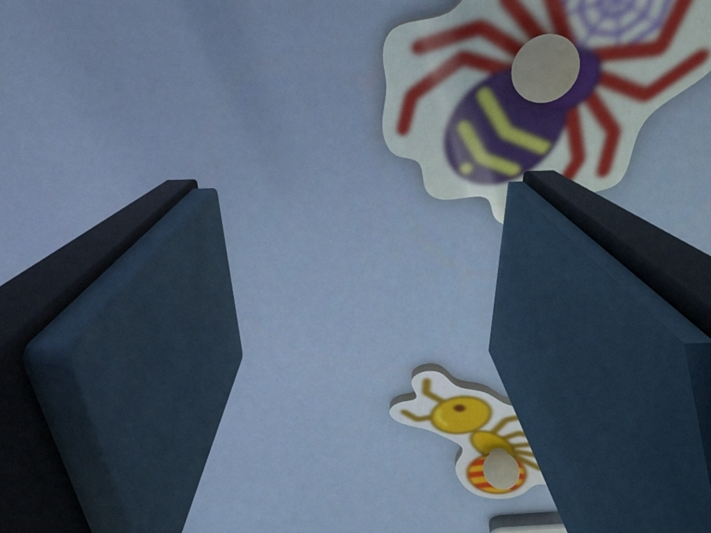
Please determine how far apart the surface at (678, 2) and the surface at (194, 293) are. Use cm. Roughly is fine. approximately 10 cm
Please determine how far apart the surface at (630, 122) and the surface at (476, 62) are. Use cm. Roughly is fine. approximately 4 cm
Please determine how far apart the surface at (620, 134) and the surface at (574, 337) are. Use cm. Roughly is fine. approximately 8 cm
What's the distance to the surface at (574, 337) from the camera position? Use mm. approximately 46 mm
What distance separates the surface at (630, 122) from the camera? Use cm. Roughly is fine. approximately 10 cm
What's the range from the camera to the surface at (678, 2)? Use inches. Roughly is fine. approximately 3 in
